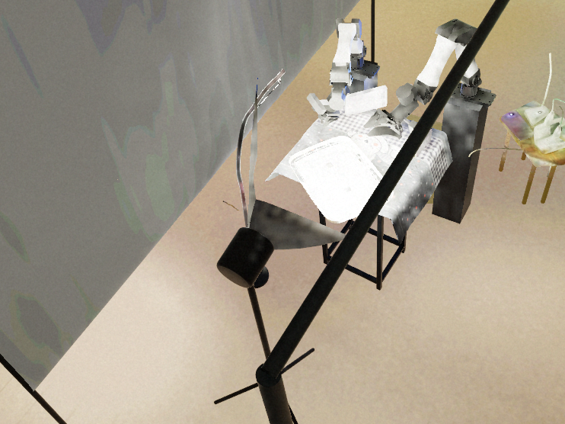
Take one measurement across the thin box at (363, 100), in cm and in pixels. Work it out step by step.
Physical span ≈ 17.8 cm
Edges: (345, 105), (386, 95)
Apparent span = √((386 - 345)² + (105 - 95)²) = 42 px
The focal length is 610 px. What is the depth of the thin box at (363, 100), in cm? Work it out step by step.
Depth = focal length · physical span / apparent span = 610 · 17.8 / 42 = 258.5 cm
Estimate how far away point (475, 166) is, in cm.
283.1
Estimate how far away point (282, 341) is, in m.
0.532
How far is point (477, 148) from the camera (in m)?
2.706
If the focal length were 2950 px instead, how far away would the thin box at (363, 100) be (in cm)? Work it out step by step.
Depth = focal length · physical span / apparent span = 2950 · 17.8 / 42 = 1250.2 cm
